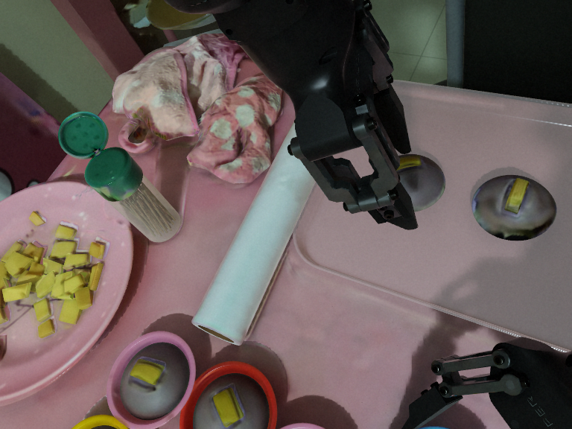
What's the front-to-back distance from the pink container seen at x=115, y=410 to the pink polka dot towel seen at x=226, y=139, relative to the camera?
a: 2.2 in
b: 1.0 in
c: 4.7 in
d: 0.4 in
c
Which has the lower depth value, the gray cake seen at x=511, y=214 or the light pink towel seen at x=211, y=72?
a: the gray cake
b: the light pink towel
a
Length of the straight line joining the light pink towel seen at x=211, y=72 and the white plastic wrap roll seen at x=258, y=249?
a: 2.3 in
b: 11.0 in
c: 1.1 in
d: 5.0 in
b
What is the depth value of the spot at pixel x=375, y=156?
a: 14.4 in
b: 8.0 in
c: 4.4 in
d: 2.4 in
b
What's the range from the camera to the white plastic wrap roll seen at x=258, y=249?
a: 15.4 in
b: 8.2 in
a
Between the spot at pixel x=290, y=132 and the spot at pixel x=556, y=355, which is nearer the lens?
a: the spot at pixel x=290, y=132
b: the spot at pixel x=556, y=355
b
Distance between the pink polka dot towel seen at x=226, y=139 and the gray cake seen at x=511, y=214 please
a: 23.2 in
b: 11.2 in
b
